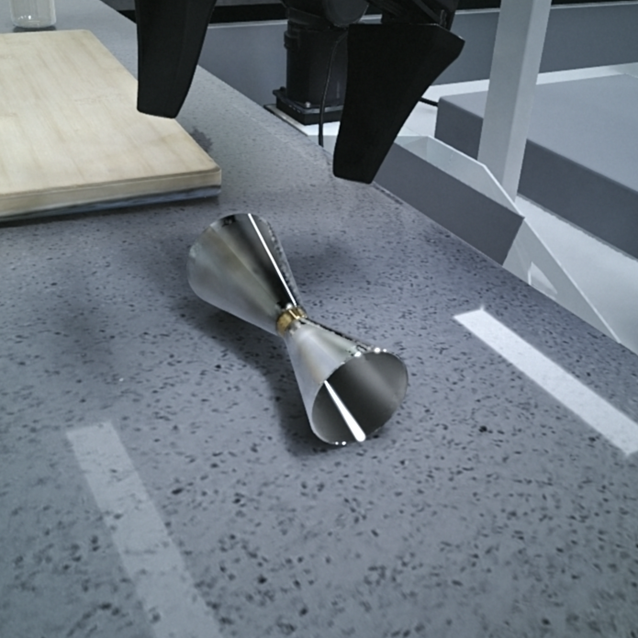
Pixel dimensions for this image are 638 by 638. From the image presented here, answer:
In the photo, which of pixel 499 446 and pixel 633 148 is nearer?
pixel 499 446

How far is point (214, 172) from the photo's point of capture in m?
0.490

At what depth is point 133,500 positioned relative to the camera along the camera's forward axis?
0.281m

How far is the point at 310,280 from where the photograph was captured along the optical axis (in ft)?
1.385

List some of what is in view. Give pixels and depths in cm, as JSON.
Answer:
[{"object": "clear beaker", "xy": [38, 10], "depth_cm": 84.8}, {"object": "silver metal jigger", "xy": [254, 263], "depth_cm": 35.3}]

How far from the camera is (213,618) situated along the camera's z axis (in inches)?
9.52

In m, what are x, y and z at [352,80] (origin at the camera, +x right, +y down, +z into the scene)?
(0.015, -0.108, 0.379)

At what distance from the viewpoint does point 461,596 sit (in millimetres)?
254

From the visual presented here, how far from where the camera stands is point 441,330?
0.387 metres

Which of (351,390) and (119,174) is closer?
(351,390)

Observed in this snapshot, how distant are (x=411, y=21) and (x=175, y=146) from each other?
0.207m

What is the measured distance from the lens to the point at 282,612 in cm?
24.5

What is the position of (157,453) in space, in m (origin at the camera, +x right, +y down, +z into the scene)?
(-0.059, 0.049, 0.303)

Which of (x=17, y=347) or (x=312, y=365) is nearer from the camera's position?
(x=312, y=365)

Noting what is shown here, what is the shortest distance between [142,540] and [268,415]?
0.253ft

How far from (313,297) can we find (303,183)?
149 mm

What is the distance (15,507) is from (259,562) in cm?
8.4

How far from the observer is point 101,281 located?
0.410 m
